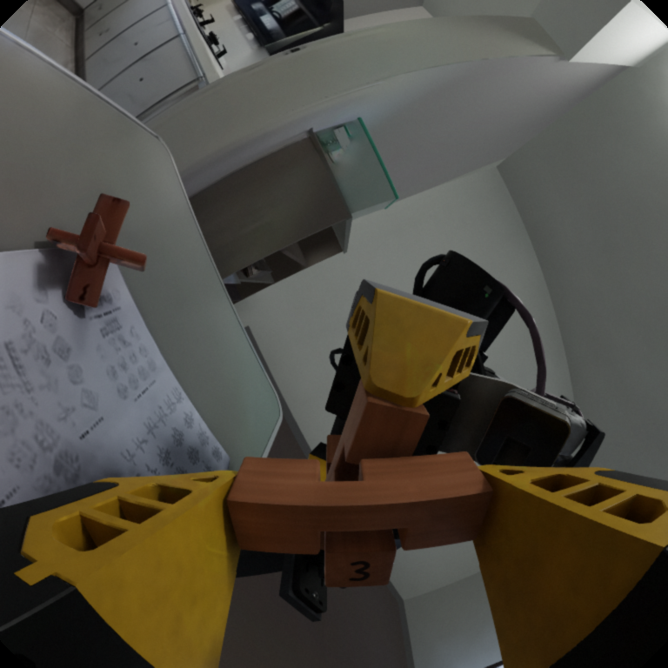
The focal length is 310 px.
- the translucent green box seen at (366, 194) range from camera (cm): 88.3
- the translucent green box seen at (366, 194) distance from the wooden burr puzzle seen at (101, 244) (cm): 83.6
- the wooden burr puzzle seen at (101, 244) camera depth (cm): 17.8
- nearer to lens (the spot at pixel (149, 452) / the spot at pixel (38, 389)): spot at pixel (38, 389)
